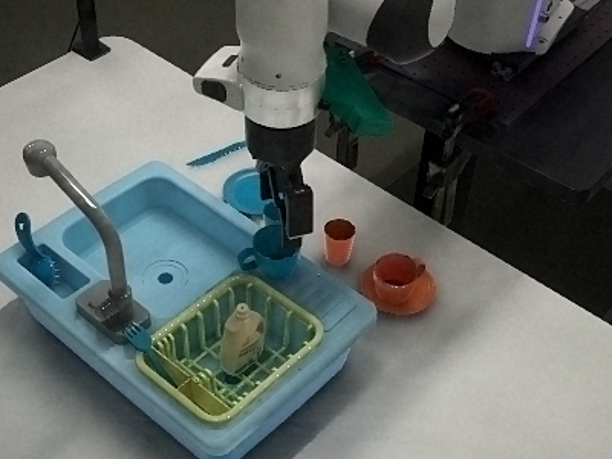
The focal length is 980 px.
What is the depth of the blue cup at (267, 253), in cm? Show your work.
True span ≈ 6.0 cm
Endpoints: (252, 238), (289, 275)
Span in pixels = √((289 − 252)² + (275 − 238)²) = 52 px
Depth = focal length × true span ÷ span in pixels = 980 × 6.0 ÷ 52 = 113.1 cm
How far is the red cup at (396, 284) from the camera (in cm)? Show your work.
True span ≈ 6.6 cm
Endpoints: (392, 302), (403, 254)
Span in pixels = √((403 − 392)² + (302 − 254)²) = 49 px
Depth = focal length × true span ÷ span in pixels = 980 × 6.6 ÷ 49 = 132.0 cm
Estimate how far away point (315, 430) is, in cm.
112.1
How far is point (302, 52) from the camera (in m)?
0.906
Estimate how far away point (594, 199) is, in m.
2.123
